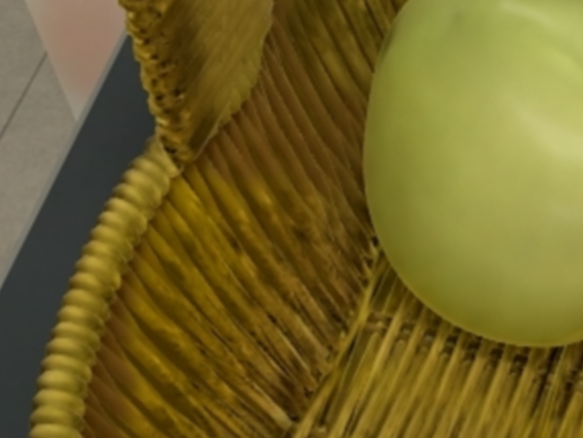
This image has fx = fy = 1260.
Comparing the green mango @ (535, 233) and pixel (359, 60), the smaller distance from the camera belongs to the green mango @ (535, 233).
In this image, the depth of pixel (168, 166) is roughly 0.244 meters.
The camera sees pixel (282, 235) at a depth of 0.278 meters.
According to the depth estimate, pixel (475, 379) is 0.288 meters from the camera.
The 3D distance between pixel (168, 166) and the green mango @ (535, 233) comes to 0.074 meters.
